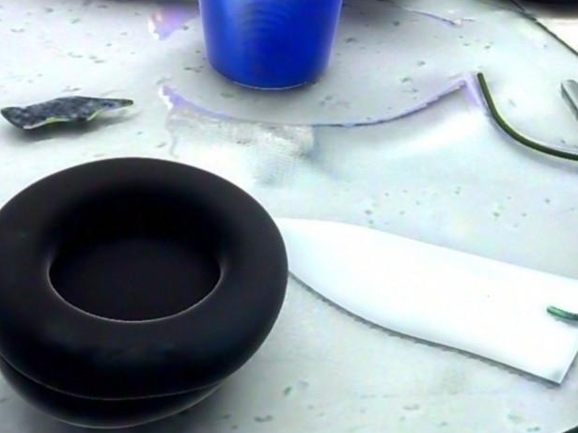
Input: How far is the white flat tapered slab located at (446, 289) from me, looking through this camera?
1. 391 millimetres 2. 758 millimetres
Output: 1.
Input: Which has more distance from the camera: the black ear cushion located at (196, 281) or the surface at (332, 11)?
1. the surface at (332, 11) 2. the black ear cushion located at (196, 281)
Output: 1.
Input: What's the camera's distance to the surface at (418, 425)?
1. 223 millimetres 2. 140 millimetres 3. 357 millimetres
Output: 3.
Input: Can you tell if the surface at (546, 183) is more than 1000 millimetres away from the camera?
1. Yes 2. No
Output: 2.
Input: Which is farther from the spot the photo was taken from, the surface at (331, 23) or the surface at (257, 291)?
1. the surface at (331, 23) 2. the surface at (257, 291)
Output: 1.
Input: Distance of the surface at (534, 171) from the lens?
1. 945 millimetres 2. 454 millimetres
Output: 2.
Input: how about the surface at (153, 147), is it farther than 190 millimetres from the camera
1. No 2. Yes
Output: 2.
